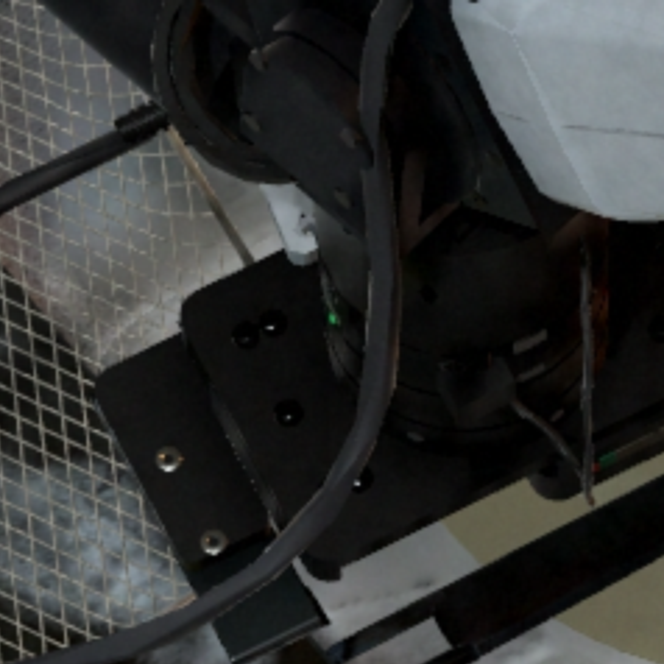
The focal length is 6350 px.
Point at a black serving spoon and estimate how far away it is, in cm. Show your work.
Position in the image: (609, 531)
Edges: (545, 532), (581, 602)
Size in the image = √((581 − 545)² + (602 − 532)²) = 79 px
True size ≈ 2.0 cm
Distance from the camera = focal length × true size ÷ size in the image = 6350 × 2.0 ÷ 79 = 160.8 cm
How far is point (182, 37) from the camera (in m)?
1.176
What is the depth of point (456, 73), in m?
1.098
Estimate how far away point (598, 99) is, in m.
1.077
